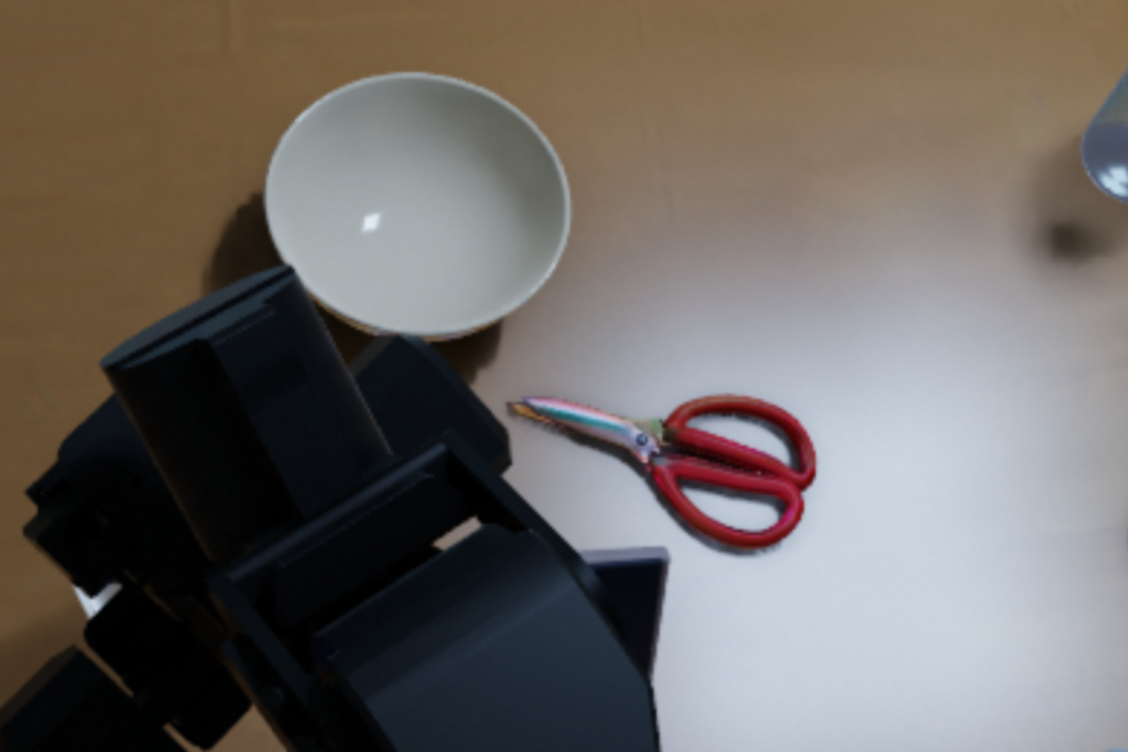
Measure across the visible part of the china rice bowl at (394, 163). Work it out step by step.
Physical size ≈ 14.1 cm
Edges: (315, 102), (519, 306)
Apparent size = √((519 − 315)² + (306 − 102)²) = 288 px
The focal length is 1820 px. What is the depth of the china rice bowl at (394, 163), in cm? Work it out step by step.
Depth = focal length × physical size ÷ apparent size = 1820 × 14.1 ÷ 288 = 89.1 cm
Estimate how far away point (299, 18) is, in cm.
97.4
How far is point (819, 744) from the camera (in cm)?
84.1
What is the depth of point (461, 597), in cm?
43.2
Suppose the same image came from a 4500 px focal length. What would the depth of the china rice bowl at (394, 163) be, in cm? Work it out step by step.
Depth = focal length × physical size ÷ apparent size = 4500 × 14.1 ÷ 288 = 220.3 cm
